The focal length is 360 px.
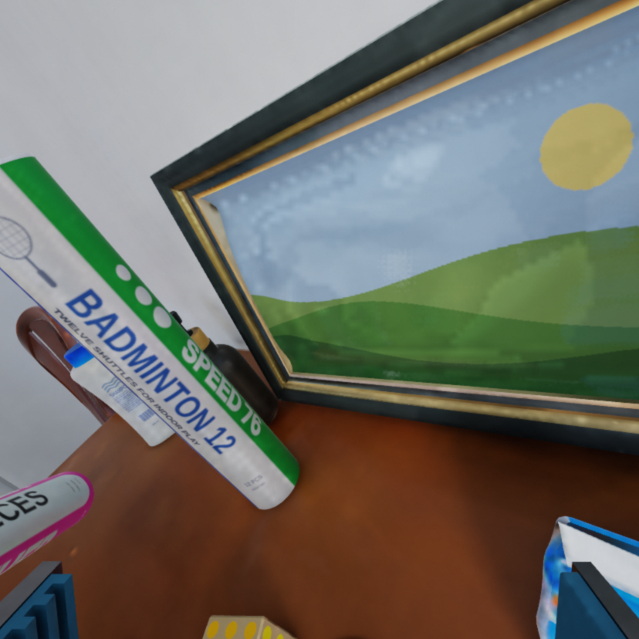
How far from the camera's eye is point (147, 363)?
32.4cm

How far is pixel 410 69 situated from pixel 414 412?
32.9 cm

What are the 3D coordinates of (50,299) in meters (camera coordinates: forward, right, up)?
(0.286, -0.198, 0.016)

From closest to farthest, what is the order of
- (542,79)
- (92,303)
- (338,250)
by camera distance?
(542,79)
(92,303)
(338,250)

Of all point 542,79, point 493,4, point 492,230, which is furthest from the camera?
point 492,230

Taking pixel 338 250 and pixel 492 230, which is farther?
pixel 338 250

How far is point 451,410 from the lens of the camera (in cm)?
37.5

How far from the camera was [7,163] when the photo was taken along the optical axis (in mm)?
254

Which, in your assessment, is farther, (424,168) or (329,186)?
(329,186)

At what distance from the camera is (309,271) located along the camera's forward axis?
1.306 feet

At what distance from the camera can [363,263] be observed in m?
0.350

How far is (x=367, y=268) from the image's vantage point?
1.151 ft

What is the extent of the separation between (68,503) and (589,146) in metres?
0.614

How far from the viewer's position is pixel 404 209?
29.7 centimetres

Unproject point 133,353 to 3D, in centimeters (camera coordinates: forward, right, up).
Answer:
(31.7, -15.2, -2.6)

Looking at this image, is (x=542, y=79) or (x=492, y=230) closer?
(x=542, y=79)

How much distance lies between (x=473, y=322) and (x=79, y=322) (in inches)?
12.63

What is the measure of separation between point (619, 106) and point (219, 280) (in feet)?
1.394

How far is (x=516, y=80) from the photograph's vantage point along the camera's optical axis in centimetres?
21.2

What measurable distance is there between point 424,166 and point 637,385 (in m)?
0.240

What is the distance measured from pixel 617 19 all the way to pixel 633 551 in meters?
0.287

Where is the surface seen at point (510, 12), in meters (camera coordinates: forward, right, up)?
(0.178, 0.103, 0.165)

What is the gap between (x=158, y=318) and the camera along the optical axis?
12.96 inches
